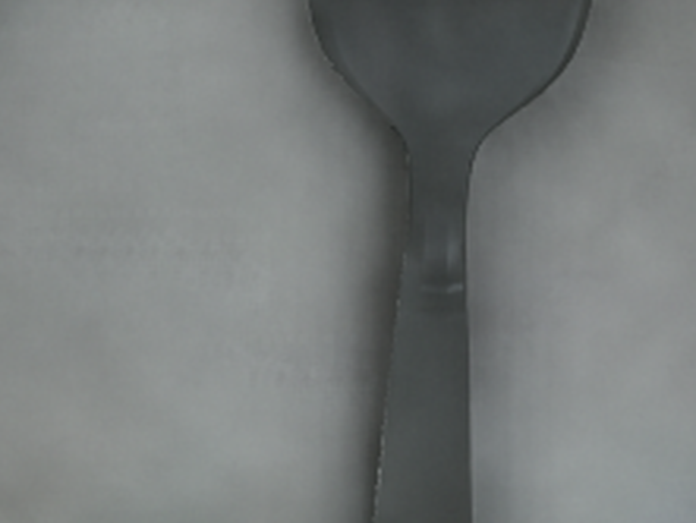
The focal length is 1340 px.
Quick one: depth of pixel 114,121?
about 14.1 centimeters
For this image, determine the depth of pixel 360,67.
about 12.9 centimeters
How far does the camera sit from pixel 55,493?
about 17.2 centimeters
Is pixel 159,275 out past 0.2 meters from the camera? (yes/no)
no
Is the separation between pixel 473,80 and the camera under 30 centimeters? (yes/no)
yes
